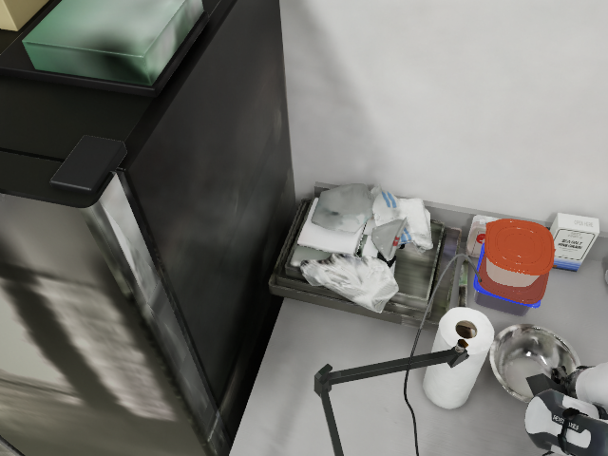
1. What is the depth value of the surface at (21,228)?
Approx. 2.5 feet
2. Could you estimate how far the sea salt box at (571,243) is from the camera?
Approx. 4.8 feet
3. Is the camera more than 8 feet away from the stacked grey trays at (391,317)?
No
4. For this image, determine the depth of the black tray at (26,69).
Approx. 2.9 feet
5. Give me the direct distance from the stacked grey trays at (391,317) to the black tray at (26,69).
Approx. 3.1 feet
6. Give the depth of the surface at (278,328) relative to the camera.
Approx. 4.9 feet
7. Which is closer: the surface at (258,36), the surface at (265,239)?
The surface at (258,36)
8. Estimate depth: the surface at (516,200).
Approx. 4.9 feet
